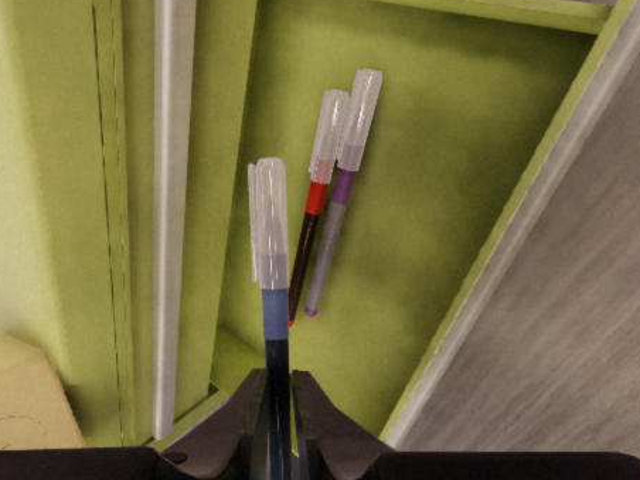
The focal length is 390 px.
Q: Between pixel <425, 63> and the pale purple pen at <332, 232>, what's closest to the camera?
A: Pixel <425, 63> is closer to the camera.
Q: Need to know the nearer one: the dark brown pen at <317, 187> or pixel <118, 337>.
A: Pixel <118, 337>, by the look of it.
Q: Looking at this photo, would you say pixel <67, 387> is nearer to the camera than pixel <394, 242>?
A: yes
Q: If you measured from the camera, would pixel <191, 459> or pixel <333, 174> be closer?
A: pixel <191, 459>
